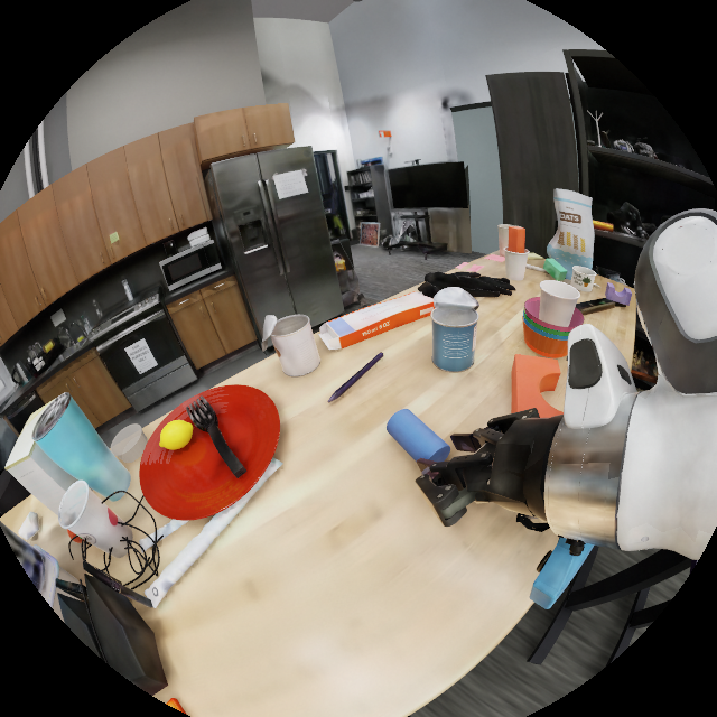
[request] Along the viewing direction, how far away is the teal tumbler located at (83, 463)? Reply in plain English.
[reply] Estimated at 8.9 inches.
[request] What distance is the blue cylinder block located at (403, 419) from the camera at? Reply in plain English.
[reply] It's 12.5 inches away.
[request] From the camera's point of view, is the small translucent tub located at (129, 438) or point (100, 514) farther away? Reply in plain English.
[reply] Farther: the small translucent tub located at (129, 438)
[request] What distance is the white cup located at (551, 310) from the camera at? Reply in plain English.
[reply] It's about 14.7 inches away.
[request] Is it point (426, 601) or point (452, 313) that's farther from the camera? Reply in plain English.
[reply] Looks like point (452, 313).
